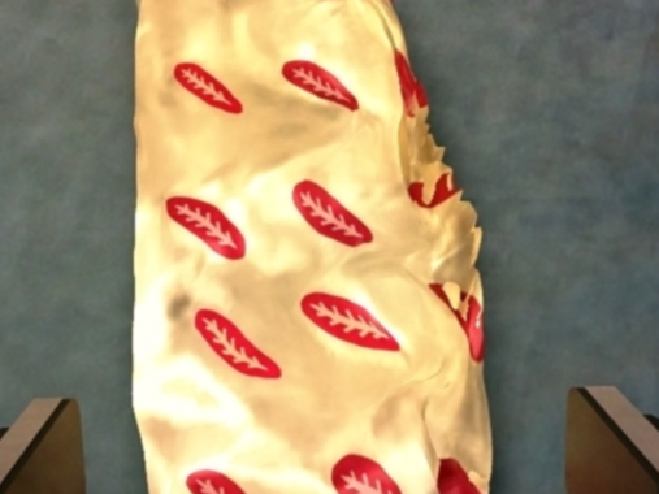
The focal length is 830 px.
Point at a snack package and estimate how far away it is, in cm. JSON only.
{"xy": [316, 160], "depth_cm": 20.4}
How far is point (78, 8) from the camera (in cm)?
25.8
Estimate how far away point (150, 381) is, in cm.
17.7
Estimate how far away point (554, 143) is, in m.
0.233
